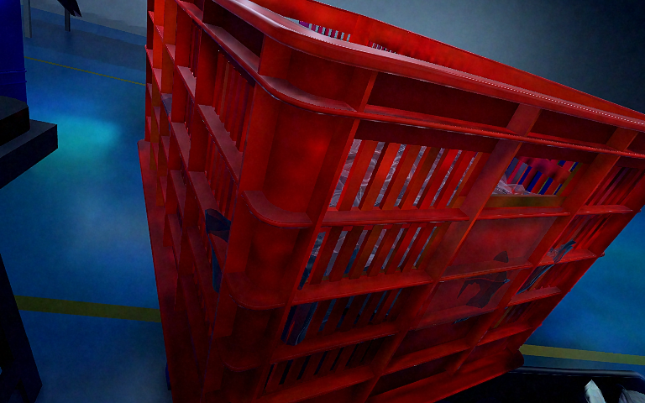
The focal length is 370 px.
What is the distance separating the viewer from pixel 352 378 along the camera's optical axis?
0.35 meters

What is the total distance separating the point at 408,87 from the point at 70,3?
0.15 metres

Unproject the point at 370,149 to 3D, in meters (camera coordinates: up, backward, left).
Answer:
(0.029, -0.202, -0.026)

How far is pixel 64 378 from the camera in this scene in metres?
0.83

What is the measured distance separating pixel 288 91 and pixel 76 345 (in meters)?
1.03

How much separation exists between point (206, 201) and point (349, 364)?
202mm

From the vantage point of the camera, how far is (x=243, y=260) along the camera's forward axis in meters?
0.24

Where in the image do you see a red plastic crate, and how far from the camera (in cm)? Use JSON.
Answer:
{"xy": [460, 99], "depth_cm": 21.0}

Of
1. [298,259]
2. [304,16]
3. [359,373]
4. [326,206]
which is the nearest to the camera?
[326,206]

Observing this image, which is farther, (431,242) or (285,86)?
(431,242)

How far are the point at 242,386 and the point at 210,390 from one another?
0.110 feet

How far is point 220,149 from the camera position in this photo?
0.814ft

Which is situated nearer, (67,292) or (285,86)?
(285,86)

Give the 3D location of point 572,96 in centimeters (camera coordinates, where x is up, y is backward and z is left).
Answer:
(13.3, -47.4, -31.8)

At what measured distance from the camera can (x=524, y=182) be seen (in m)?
0.52

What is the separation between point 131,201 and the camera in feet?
5.02

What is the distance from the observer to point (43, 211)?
4.355 ft

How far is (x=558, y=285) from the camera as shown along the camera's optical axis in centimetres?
46.8
